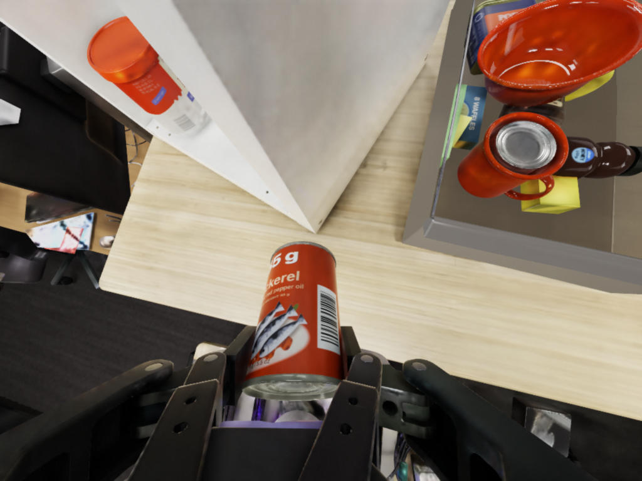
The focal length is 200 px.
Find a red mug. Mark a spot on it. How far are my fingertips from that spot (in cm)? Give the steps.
Where the fingertips would meet: at (300, 340), depth ≈ 12.8 cm
Red mug: at (478, 179), depth ≈ 27.8 cm
Forward = object depth - fingertip depth = 27.8 - 12.8 = 15.0 cm
Right of the fingertips ≈ 23.7 cm
Down from the fingertips ≈ -15.2 cm
Straight-line distance = sqrt(forward^2 + right^2 + down^2) = sqrt(15.0^2 + 23.7^2 + (-15.2)^2) = 31.9 cm
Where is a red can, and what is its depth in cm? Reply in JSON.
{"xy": [307, 356], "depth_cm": 9.1}
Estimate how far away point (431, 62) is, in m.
0.37
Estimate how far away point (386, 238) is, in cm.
31.7
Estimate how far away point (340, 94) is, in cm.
15.6
